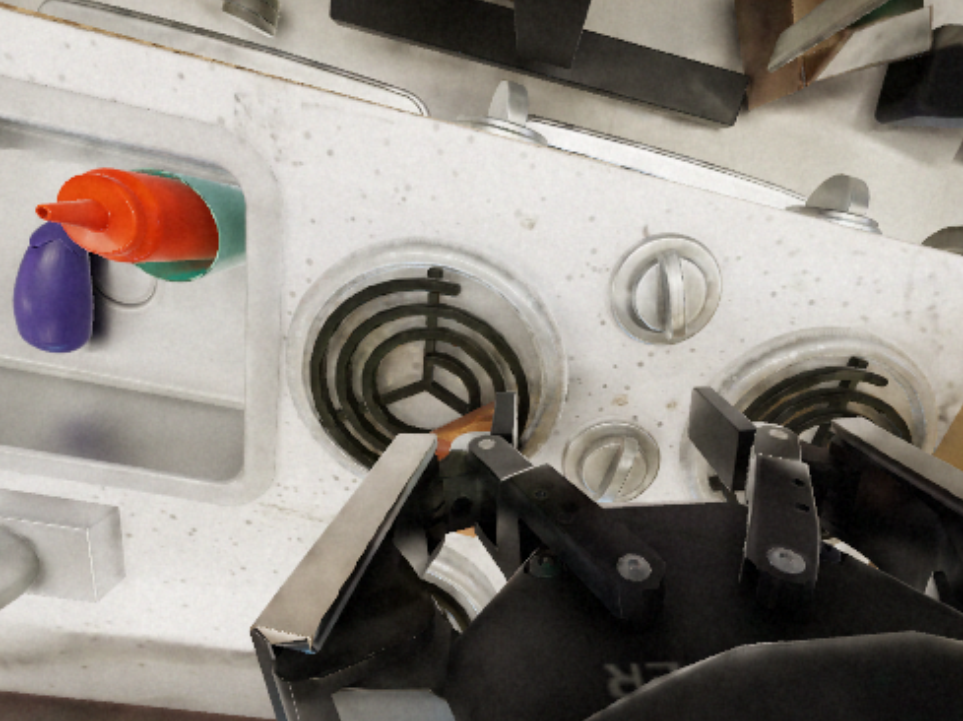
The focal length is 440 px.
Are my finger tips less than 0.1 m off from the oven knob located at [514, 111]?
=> No
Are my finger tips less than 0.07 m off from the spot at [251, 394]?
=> No
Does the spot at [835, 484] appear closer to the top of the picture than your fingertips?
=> No
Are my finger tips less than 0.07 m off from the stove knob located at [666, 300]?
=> Yes
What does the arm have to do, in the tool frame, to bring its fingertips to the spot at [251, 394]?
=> Left by 0.165 m, then down by 0.016 m, then forward by 0.048 m
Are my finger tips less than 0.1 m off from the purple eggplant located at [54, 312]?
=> No
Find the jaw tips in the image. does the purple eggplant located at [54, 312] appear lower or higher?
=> Higher
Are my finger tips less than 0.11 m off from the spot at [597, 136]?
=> No
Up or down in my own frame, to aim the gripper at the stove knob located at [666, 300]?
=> Up
